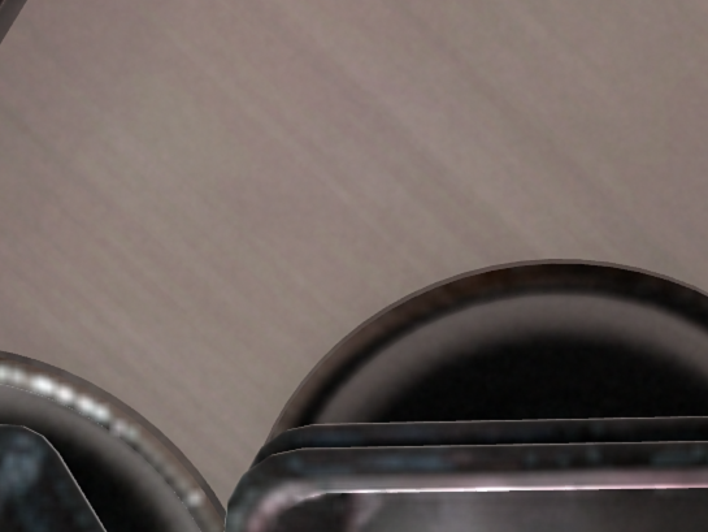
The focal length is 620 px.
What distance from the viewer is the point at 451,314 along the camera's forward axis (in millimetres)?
100

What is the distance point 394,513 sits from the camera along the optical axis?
9.7cm

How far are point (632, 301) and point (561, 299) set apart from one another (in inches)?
0.43

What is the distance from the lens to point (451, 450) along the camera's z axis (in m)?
0.074

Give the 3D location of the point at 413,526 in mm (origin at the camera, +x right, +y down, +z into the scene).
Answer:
(10, 41, 97)

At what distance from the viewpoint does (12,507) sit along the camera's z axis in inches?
4.08

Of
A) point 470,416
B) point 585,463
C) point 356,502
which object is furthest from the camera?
point 470,416

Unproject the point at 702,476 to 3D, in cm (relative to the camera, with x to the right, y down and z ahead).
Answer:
(4.1, 2.5, 6.9)

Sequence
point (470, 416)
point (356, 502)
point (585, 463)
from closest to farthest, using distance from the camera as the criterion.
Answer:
point (585, 463) → point (356, 502) → point (470, 416)

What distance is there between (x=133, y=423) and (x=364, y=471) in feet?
0.166

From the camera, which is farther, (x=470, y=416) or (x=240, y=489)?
(x=470, y=416)

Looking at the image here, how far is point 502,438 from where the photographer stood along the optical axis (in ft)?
0.262

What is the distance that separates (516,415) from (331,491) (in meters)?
0.052

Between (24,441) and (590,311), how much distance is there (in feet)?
0.325

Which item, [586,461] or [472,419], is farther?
[472,419]

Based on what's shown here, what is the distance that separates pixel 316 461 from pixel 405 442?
0.043 ft

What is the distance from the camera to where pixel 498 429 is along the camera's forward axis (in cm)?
8.0

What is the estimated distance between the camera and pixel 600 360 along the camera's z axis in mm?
111

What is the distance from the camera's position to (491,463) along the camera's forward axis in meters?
0.072

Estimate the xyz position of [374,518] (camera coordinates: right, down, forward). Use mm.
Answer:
(3, 40, 97)

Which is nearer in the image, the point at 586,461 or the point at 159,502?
the point at 586,461

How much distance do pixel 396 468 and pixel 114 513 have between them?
80 mm

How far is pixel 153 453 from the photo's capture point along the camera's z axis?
4.21 inches
